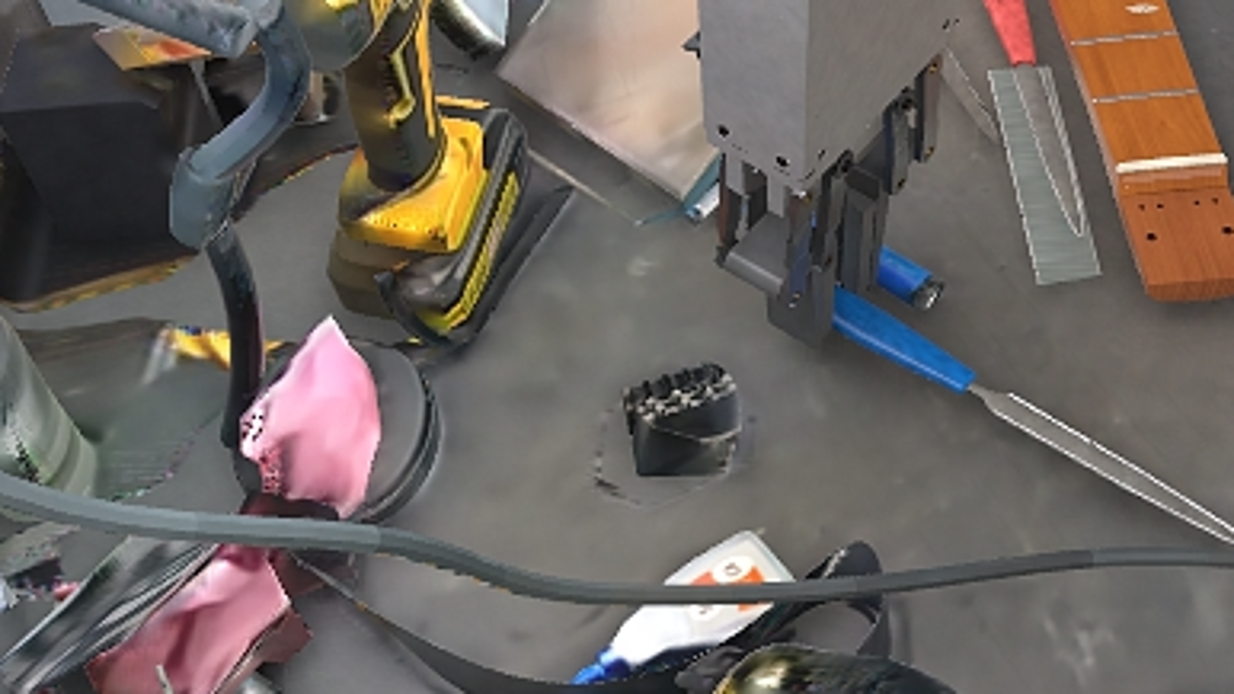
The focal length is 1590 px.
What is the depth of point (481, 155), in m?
0.686
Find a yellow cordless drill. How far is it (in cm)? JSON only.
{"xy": [423, 225], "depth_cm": 65.4}
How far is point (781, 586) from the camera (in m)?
0.438
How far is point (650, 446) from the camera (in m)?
0.613
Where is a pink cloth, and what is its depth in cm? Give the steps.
Location: (289, 436)
Edge pixels: (268, 381), (373, 460)
Span in the image = √((373 - 268)² + (460 - 381)²) = 131 px
True span ≈ 5.1 cm
Depth = focal length × true span / span in the image = 1590 × 5.1 / 131 = 61.9 cm
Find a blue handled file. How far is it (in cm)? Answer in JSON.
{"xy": [861, 311], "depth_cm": 62.3}
